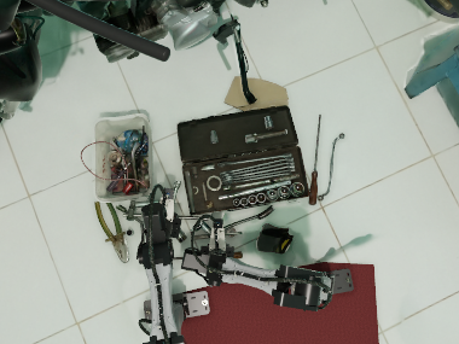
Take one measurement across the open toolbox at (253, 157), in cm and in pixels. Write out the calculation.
Real size ≈ 40.8 cm
Edge pixels: (181, 168), (300, 150)
Apparent size = √((300 − 181)² + (168 − 150)²) = 120 px
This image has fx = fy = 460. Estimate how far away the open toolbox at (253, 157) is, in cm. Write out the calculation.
Depth = focal length × real size / apparent size = 460 × 40.8 / 120 = 156.4 cm
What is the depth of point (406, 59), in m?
1.677
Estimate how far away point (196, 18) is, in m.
1.323
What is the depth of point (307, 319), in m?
1.466
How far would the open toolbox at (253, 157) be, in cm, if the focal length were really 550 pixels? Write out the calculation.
Depth = focal length × real size / apparent size = 550 × 40.8 / 120 = 187.0 cm
